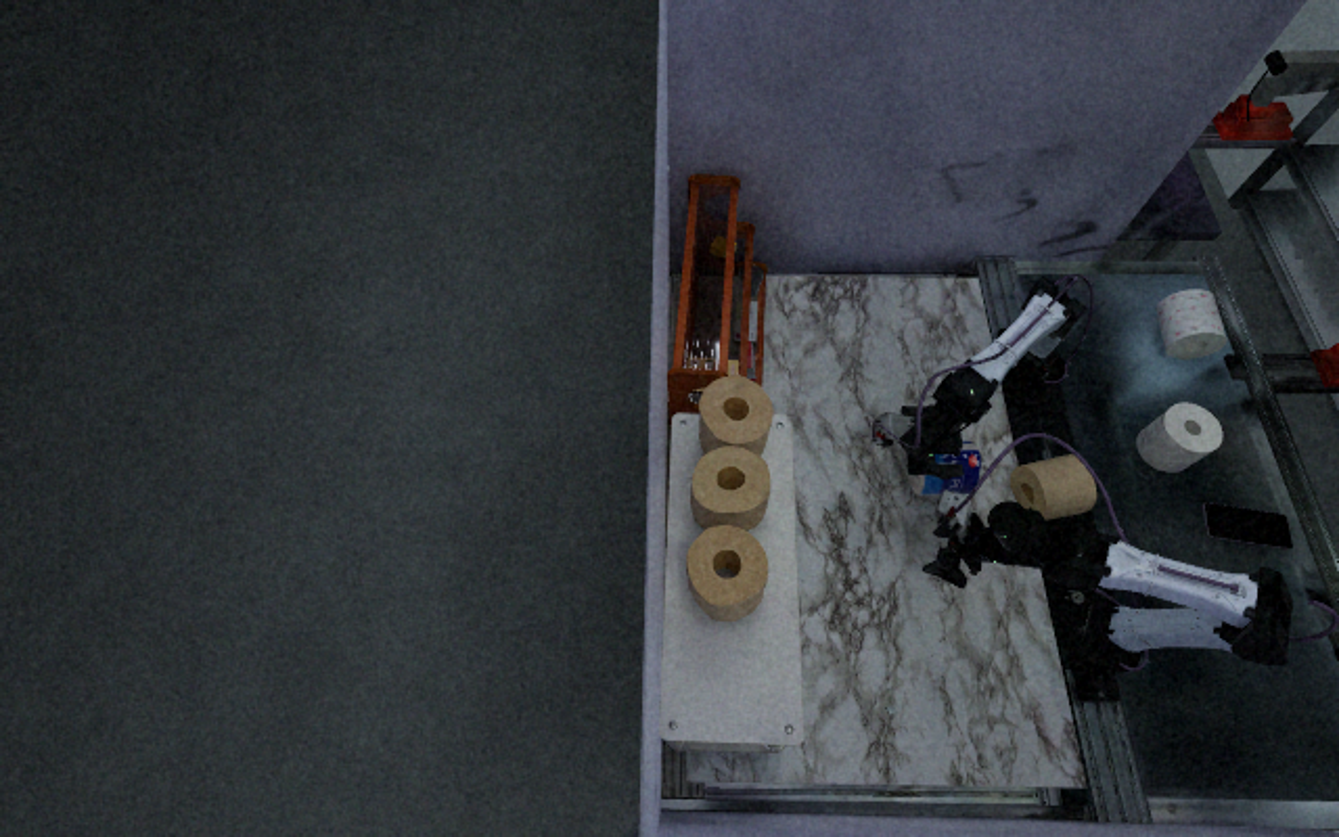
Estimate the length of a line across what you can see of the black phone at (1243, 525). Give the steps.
Physical size ≈ 16.7 cm
Edge pixels: (1203, 519), (1290, 533)
Size in the image = √((1290 - 1203)² + (533 - 519)²) = 88 px
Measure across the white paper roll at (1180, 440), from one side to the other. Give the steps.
Physical size ≈ 11.2 cm
Edge pixels: (1163, 414), (1195, 462)
Size in the image = √((1195 - 1163)² + (462 - 414)²) = 58 px
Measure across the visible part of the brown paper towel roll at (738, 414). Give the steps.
Physical size ≈ 11.3 cm
Edge pixels: (698, 413), (774, 416)
Size in the image = √((774 - 698)² + (416 - 413)²) = 76 px
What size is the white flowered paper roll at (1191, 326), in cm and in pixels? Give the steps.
Physical size ≈ 15.7 cm
Edge pixels: (1180, 290), (1200, 357)
Size in the image = √((1200 - 1180)² + (357 - 290)²) = 70 px
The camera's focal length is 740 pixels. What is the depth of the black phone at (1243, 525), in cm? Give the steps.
Distance = focal length · physical size / size in the image = 740 · 16.7 / 88 = 140.4 cm
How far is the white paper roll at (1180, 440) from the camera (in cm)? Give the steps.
Distance = focal length · physical size / size in the image = 740 · 11.2 / 58 = 142.9 cm
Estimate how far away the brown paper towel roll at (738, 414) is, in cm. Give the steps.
Distance = focal length · physical size / size in the image = 740 · 11.3 / 76 = 110.0 cm
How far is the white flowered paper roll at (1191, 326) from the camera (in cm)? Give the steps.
Distance = focal length · physical size / size in the image = 740 · 15.7 / 70 = 166.0 cm
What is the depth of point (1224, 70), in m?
1.33
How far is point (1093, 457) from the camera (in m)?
1.56
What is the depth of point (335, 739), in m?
2.05
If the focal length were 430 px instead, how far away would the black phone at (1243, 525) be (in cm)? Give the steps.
Distance = focal length · physical size / size in the image = 430 · 16.7 / 88 = 81.6 cm
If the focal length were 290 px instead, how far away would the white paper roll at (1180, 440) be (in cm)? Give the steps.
Distance = focal length · physical size / size in the image = 290 · 11.2 / 58 = 56.0 cm
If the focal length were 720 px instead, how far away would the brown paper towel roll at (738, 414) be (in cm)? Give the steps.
Distance = focal length · physical size / size in the image = 720 · 11.3 / 76 = 107.1 cm
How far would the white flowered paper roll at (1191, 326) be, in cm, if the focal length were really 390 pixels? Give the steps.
Distance = focal length · physical size / size in the image = 390 · 15.7 / 70 = 87.5 cm
